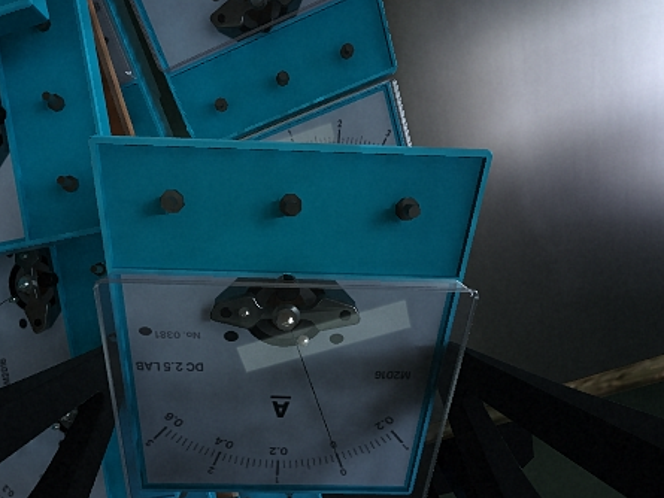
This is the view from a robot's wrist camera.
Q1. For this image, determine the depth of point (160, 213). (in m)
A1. 0.079

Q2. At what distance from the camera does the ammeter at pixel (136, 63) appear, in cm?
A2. 14.1

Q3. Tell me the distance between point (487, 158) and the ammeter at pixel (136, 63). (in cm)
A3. 14.5

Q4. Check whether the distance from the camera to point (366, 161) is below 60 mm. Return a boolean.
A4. false

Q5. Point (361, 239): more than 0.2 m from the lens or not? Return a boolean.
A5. false

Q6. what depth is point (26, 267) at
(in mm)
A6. 116

